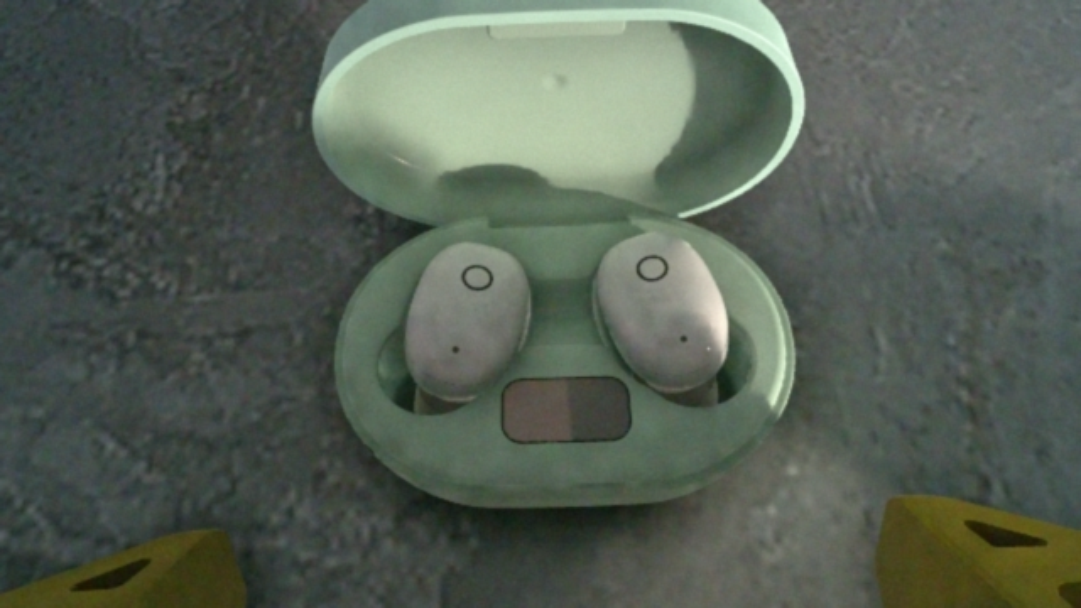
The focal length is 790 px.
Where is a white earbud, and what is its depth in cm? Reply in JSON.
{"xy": [455, 306], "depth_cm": 9.8}
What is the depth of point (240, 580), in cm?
9.6
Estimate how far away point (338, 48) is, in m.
0.088
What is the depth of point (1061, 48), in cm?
15.0
